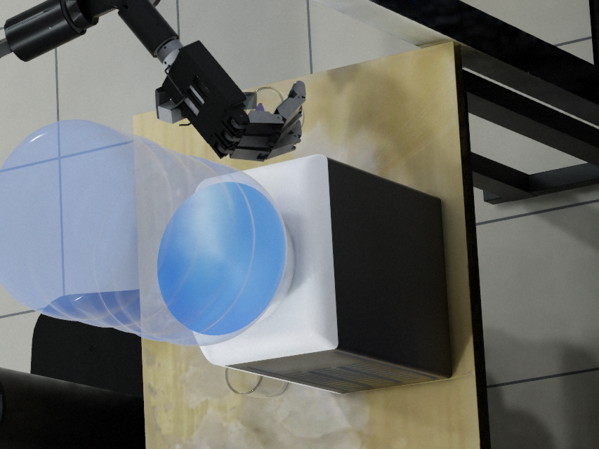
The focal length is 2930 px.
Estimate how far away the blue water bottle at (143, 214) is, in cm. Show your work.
Real span: about 25.2 cm
Edge pixels: (117, 329), (160, 144)
Apparent span = sqrt((160 - 117)^2 + (329 - 144)^2) = 190 px
Depth = focal length * real span / apparent span = 2930 * 25.2 / 190 = 388.6 cm
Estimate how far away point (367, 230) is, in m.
4.267
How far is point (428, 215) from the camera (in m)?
4.433
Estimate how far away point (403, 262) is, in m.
4.342
